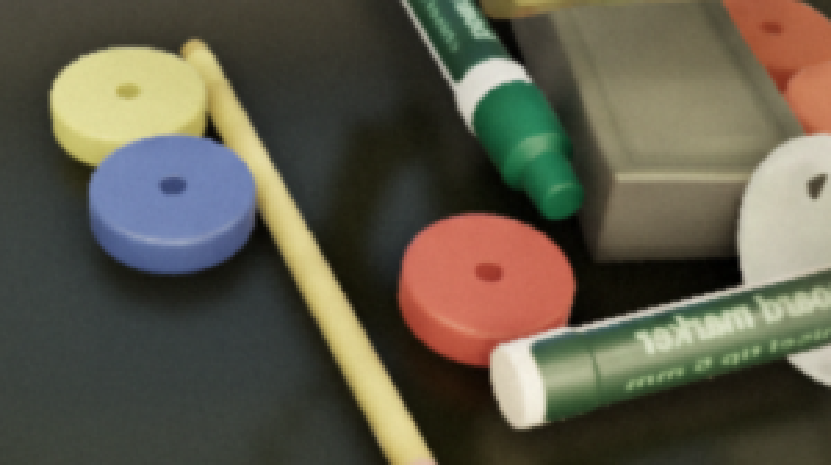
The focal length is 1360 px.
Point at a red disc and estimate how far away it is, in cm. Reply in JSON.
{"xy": [463, 316], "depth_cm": 27.8}
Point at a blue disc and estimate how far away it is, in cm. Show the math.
Location: (164, 184)
Edges: (89, 204), (254, 204)
Apparent size = 254 - 89 = 165 px
Physical size ~ 3.6 cm
Distance from the camera = focal length * physical size / apparent size = 1360 * 3.6 / 165 = 29.7 cm
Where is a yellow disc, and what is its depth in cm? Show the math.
Location: (134, 81)
Edges: (53, 120), (201, 80)
Apparent size = sqrt((201 - 53)**2 + (120 - 80)**2) = 153 px
Physical size ~ 3.7 cm
Distance from the camera = focal length * physical size / apparent size = 1360 * 3.7 / 153 = 32.9 cm
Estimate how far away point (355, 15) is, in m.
0.375
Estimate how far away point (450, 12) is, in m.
0.348
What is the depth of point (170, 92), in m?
0.326
